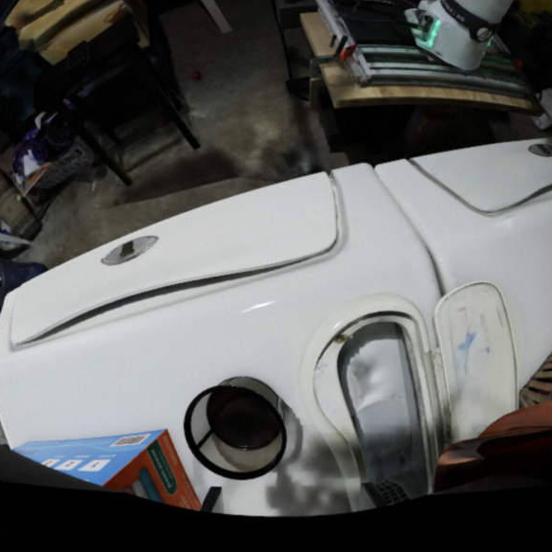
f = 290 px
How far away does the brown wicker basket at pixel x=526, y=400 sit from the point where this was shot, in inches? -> 7.8 inches.
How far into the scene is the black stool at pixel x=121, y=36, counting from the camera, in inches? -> 25.0 inches.
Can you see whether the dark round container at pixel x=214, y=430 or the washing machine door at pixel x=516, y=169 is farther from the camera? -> The washing machine door.
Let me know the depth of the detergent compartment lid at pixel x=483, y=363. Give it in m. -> 0.234 meters.
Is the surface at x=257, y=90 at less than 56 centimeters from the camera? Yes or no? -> No.
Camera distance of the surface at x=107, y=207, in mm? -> 1304 millimeters.
